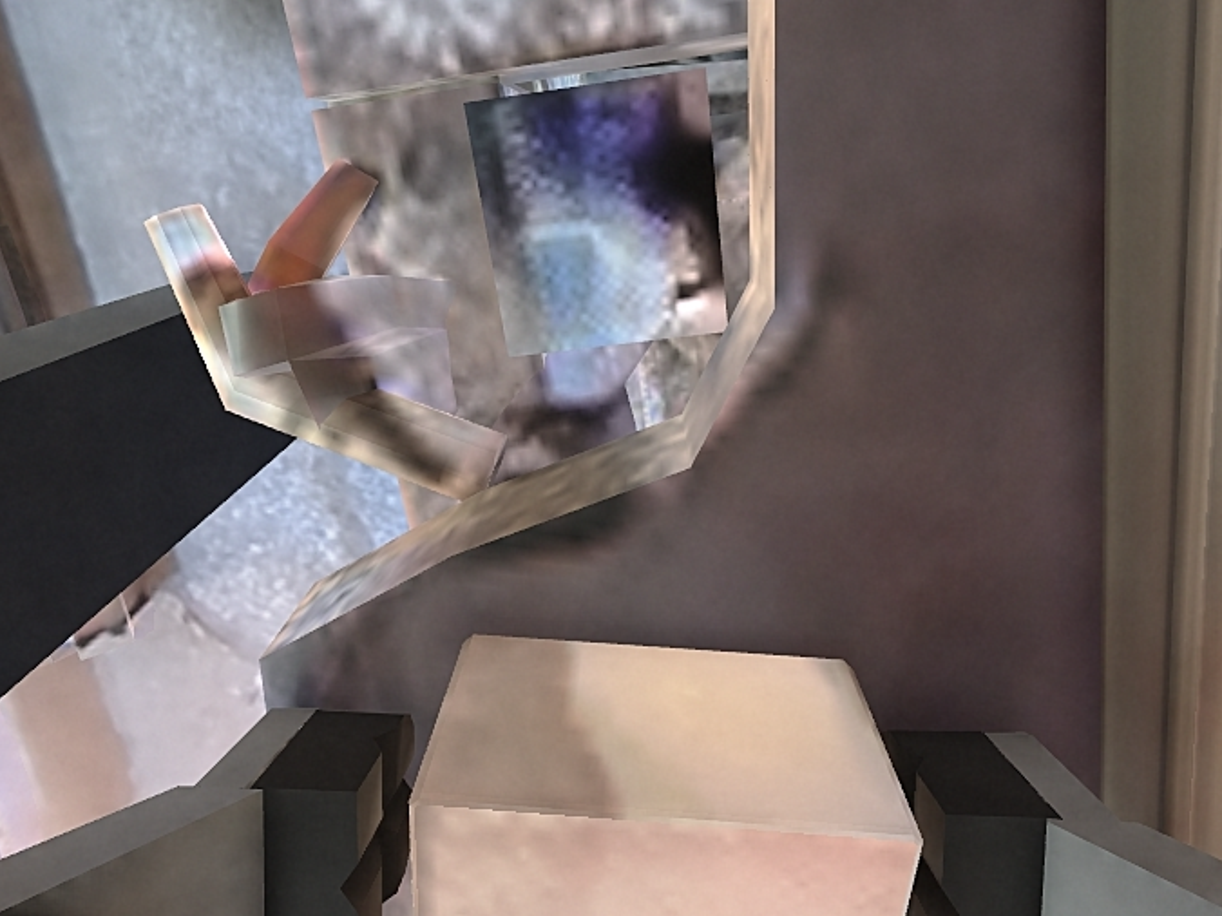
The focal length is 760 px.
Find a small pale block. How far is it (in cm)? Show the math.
Pixel: (679, 858)
Edges: (409, 816), (919, 857)
Size in the image = √((919 − 409)² + (857 − 816)²) = 512 px
Real size ≈ 4.0 cm
Distance = focal length × real size / size in the image = 760 × 4.0 / 512 = 5.9 cm
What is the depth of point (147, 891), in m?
0.057
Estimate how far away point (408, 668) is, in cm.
8.2
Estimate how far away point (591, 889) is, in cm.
6.1
